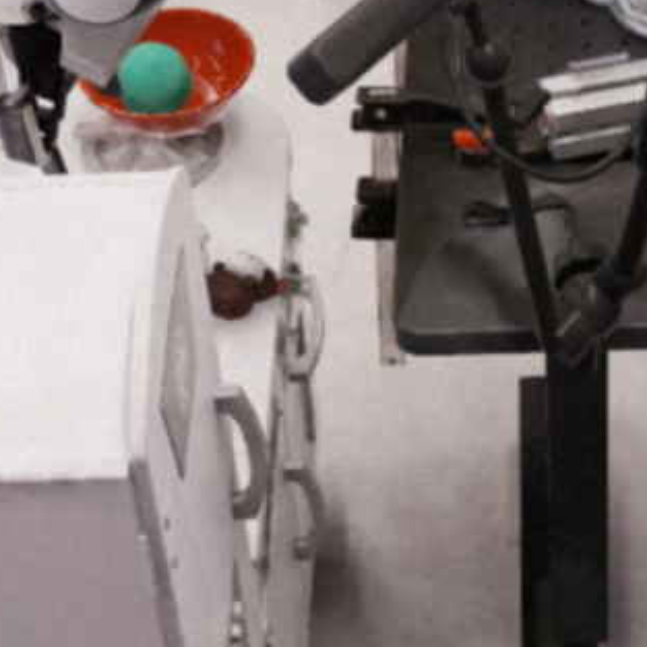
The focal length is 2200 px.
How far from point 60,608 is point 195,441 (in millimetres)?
150

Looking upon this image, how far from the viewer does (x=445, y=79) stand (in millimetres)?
1530

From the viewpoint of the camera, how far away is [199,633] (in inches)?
53.59

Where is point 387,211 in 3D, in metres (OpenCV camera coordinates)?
(0.044, -0.076, 1.507)

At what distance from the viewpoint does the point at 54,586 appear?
49.56 inches

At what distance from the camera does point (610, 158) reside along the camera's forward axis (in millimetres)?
1126

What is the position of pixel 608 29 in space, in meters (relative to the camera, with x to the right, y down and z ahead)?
(0.199, -0.205, 1.535)

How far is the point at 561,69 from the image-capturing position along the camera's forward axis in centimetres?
147.4

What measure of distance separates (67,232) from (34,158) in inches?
14.62

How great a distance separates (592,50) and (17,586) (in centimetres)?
55.9

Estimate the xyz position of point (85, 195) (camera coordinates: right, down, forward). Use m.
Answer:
(-0.148, -0.080, 1.365)

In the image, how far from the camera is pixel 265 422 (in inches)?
68.31

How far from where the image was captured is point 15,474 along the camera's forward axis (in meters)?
1.200

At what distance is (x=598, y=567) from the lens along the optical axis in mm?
1925

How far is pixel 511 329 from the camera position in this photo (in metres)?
1.348
